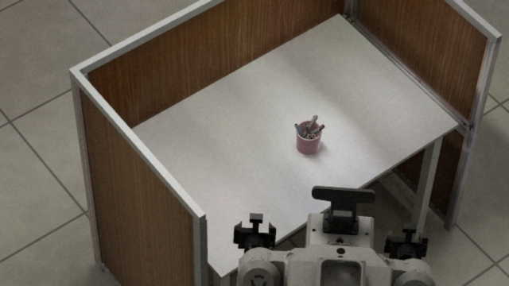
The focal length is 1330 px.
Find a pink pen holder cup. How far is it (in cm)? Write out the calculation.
Position in the image: (306, 149)
Opposite edges: (295, 142), (319, 142)
Size in pixels = 319 − 295 = 24 px
Actual size ≈ 8.5 cm
Distance = focal length × actual size / size in pixels = 1330 × 8.5 / 24 = 471.0 cm
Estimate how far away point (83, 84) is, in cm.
440.6
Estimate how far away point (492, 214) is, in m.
5.577
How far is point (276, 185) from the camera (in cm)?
473.1
